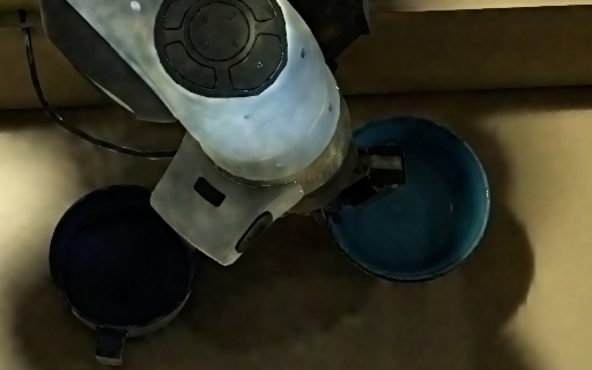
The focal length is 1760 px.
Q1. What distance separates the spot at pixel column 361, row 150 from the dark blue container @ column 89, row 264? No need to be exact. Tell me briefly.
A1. Approximately 1 foot.

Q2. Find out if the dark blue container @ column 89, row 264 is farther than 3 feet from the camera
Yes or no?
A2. Yes.

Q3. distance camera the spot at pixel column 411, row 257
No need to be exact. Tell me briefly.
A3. Maybe 4 feet.

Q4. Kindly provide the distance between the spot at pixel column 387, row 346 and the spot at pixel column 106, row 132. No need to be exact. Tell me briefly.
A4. The distance is about 1 foot.

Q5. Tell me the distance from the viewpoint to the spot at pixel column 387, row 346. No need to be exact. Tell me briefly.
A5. Its depth is about 4 feet.

